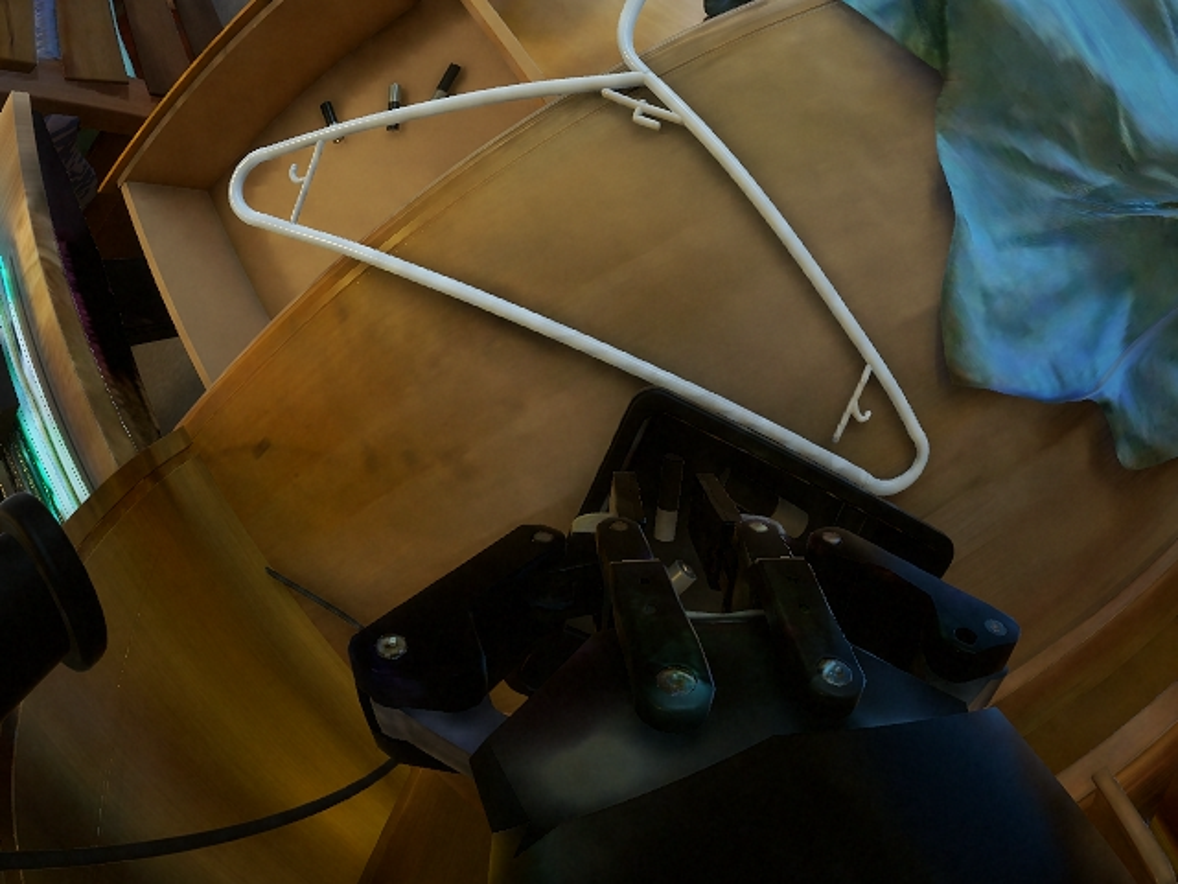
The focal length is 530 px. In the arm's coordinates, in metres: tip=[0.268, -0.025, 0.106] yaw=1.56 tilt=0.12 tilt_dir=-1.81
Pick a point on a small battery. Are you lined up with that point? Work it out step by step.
Small battery: at (672, 487)
Going straight down, the gripper lands at: (657, 431)
Error right in the picture ≈ 0.009 m
Error up in the picture ≈ -0.025 m
Picture right, in the arm's axes = (cos(yaw), sin(yaw)) = (cos(1.56), sin(1.56)) = (0.011, 1.000)
Picture up, in the arm's axes = (-sin(yaw), cos(yaw)) = (-1.000, 0.011)
Move = error right × picture right + error up × picture up = 0.009 × (0.011, 1.000) + (-0.025) × (-1.000, 0.011) = (0.025, 0.009) m
Goal = tip + move = (0.268, -0.025) + (0.025, 0.009) = (0.293, -0.016) m
Distance to move = √(0.025² + 0.009²) = 0.027 m
Lined up (within 0.02 m)? 0.027 ≥ 0.02, so no
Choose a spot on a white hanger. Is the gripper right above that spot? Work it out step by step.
White hanger: at (729, 164)
Going straight down, the gripper lands at: (657, 431)
Error right in the picture ≈ 0.026 m
Error up in the picture ≈ 0.128 m
Picture right, in the arm's axes = (cos(yaw), sin(yaw)) = (cos(1.56), sin(1.56)) = (0.011, 1.000)
Picture up, in the arm's axes = (-sin(yaw), cos(yaw)) = (-1.000, 0.011)
Move = error right × picture right + error up × picture up = 0.026 × (0.011, 1.000) + 0.128 × (-1.000, 0.011) = (-0.128, 0.027) m
Goal = tip + move = (0.268, -0.025) + (-0.128, 0.027) = (0.140, 0.002) m
Distance to move = √((-0.128)² + 0.027²) = 0.131 m
Lined up (within 0.02 m)? 0.131 ≥ 0.02, so no
